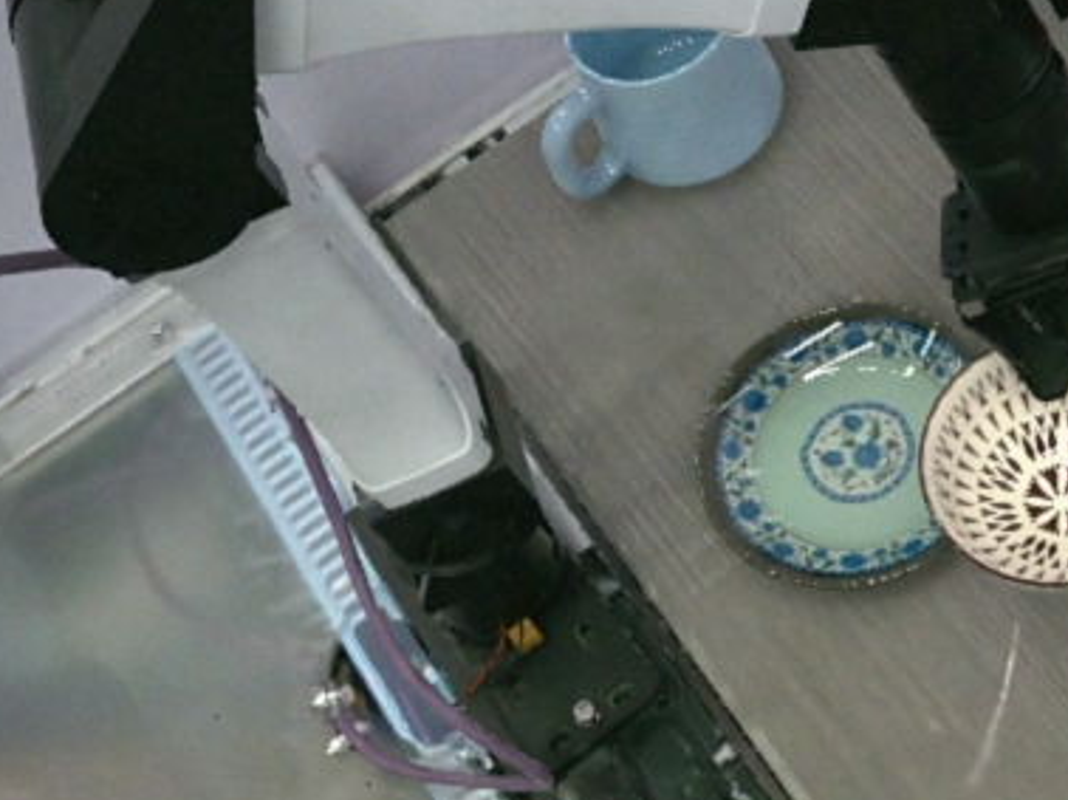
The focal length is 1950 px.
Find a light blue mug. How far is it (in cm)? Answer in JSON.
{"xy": [682, 83], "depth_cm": 98.1}
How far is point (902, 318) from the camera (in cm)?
96.1
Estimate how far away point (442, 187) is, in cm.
109.1
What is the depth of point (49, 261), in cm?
63.5
